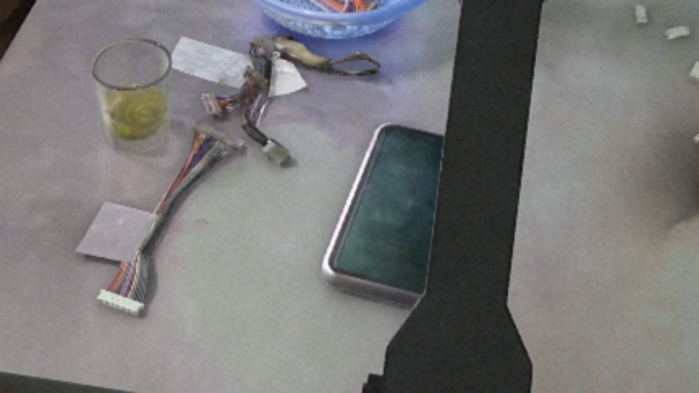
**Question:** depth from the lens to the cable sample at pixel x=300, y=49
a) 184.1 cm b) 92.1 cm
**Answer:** b

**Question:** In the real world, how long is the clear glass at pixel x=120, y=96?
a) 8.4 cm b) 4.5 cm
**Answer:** a

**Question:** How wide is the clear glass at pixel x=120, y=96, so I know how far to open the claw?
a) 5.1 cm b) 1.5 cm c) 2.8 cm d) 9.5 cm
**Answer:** a

